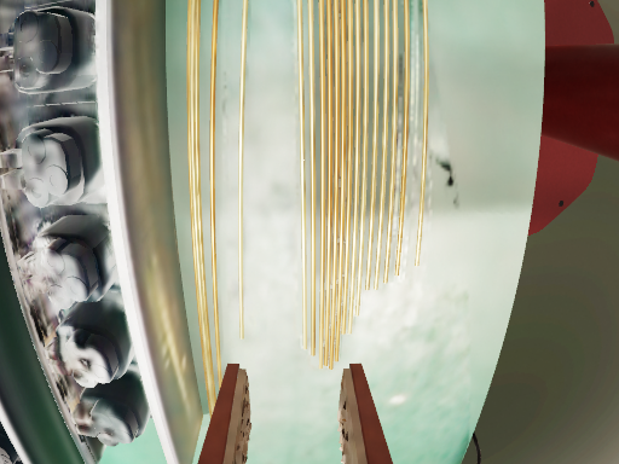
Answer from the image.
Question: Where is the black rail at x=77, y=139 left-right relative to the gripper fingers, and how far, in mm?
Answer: Estimate: 76 mm left.

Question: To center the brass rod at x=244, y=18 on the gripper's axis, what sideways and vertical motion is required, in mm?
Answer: Go 22 mm left and 115 mm up.

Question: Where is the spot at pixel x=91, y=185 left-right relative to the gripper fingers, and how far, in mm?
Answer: Estimate: 75 mm left.

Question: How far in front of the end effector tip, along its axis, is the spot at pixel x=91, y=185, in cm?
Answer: Roughly 4.3 cm ahead of the tips.

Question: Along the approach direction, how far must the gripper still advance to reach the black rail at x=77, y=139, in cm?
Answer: About 3.9 cm.

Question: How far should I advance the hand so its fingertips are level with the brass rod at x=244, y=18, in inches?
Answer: 3.6 in along the approach axis.

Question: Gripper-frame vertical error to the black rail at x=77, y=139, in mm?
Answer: You'd move 71 mm up.

